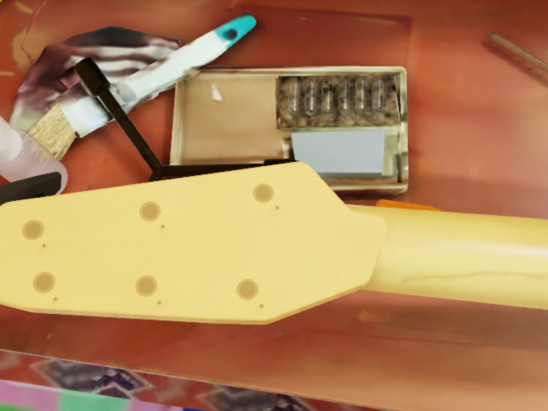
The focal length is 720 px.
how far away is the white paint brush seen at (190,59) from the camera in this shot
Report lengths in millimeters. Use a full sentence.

Looking through the camera, the white paint brush seen at (190,59) is about 496 mm away.

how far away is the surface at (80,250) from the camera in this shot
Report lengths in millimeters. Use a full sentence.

Looking through the camera, the surface at (80,250) is about 333 mm away.

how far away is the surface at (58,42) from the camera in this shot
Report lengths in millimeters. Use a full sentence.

Looking through the camera, the surface at (58,42) is about 521 mm away.

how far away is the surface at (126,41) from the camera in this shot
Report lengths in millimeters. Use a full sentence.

Looking through the camera, the surface at (126,41) is about 514 mm away.

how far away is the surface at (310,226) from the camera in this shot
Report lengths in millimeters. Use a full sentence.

Looking through the camera, the surface at (310,226) is about 339 mm away.

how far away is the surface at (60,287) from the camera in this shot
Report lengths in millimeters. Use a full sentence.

Looking through the camera, the surface at (60,287) is about 327 mm away.

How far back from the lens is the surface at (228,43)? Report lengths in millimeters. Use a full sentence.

The surface at (228,43) lies at roughly 502 mm from the camera.

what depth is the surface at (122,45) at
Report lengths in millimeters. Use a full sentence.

The depth of the surface at (122,45) is 513 mm.

